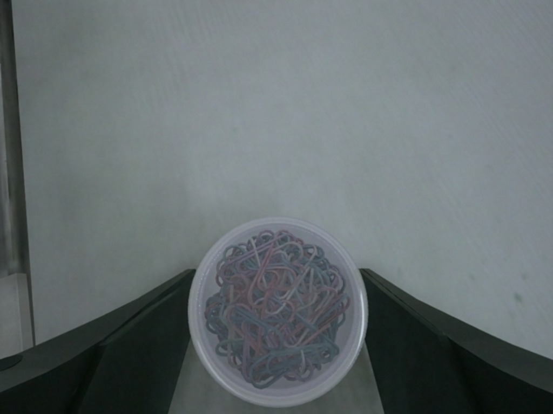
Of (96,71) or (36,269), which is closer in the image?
(36,269)

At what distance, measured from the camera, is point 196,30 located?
17.7cm

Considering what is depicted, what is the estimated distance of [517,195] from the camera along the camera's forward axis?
14.2cm

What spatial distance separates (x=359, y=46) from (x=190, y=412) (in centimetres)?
21.9

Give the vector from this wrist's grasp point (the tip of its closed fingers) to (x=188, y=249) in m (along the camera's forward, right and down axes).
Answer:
(0.018, -0.044, -0.002)

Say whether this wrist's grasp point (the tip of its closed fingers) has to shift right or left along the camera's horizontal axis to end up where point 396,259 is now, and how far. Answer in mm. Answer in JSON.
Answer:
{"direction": "right", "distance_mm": 59}

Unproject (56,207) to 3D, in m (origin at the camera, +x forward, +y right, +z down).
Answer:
(0.141, -0.115, 0.000)

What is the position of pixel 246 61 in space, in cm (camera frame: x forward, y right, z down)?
(16.9, -1.9, -9.2)

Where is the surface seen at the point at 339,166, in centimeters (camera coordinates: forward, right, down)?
(14.7, 3.5, -2.2)

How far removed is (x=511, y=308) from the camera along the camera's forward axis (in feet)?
0.41

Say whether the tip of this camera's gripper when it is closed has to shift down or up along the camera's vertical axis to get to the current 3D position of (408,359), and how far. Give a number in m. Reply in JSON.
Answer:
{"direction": "down", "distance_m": 0.020}

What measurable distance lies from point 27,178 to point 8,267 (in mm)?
47

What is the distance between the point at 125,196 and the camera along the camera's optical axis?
0.14 m

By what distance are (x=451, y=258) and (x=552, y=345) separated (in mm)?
54

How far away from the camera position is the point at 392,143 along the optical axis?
0.497ft

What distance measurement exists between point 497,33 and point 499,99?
0.05m

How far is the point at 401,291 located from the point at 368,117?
105 mm

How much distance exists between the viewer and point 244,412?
11.3 cm

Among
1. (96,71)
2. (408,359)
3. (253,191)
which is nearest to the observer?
(408,359)

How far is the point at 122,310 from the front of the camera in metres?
0.07

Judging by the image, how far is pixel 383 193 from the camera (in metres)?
0.14

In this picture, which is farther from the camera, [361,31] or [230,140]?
[361,31]

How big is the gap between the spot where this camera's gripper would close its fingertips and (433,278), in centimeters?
7.8

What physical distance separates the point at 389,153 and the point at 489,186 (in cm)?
5.5

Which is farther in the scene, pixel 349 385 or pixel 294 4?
pixel 294 4

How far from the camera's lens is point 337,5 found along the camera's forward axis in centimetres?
18.4

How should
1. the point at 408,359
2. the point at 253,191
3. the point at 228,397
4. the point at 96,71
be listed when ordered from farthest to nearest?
1. the point at 96,71
2. the point at 253,191
3. the point at 228,397
4. the point at 408,359
